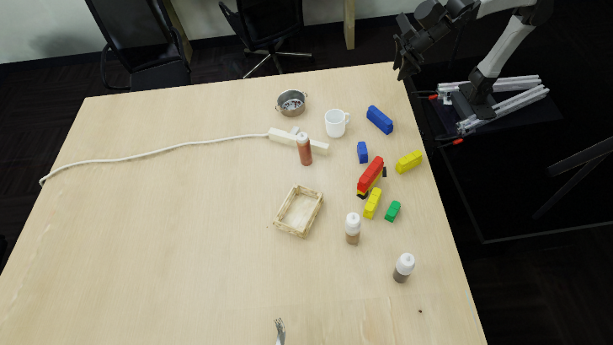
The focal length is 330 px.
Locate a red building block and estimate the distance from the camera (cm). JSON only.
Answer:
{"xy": [379, 161], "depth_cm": 111.0}

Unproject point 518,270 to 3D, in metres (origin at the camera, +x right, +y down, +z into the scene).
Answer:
(1.086, 0.501, 1.650)

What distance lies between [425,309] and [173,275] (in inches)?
31.02

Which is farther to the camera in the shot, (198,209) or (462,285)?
(198,209)

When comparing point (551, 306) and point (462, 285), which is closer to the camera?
point (462, 285)

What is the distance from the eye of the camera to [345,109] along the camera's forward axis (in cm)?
139.4

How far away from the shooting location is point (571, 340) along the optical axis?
145.9 cm

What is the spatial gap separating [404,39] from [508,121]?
1.939ft

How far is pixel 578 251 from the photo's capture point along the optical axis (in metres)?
1.668

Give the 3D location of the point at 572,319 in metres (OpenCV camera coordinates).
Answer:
(1.245, 0.687, 1.504)

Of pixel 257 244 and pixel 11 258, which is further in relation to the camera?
pixel 11 258

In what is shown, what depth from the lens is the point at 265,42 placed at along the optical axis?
2.261 meters

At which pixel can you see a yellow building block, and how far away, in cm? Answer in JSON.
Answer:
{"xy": [371, 202], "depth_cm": 106.8}

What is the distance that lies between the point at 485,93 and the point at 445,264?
0.647 metres

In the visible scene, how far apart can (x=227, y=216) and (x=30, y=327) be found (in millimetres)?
677

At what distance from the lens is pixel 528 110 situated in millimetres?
1269

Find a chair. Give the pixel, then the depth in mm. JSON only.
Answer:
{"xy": [256, 30], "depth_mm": 2191}

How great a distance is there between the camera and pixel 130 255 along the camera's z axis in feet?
3.686

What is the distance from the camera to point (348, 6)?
2479 mm

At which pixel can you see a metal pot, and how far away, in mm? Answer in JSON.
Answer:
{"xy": [296, 105], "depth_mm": 1437}

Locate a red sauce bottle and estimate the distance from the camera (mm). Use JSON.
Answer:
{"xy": [306, 152], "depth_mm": 1177}

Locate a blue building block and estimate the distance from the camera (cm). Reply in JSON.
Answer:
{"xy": [384, 126], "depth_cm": 127.0}

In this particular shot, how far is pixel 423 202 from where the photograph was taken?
3.650 feet
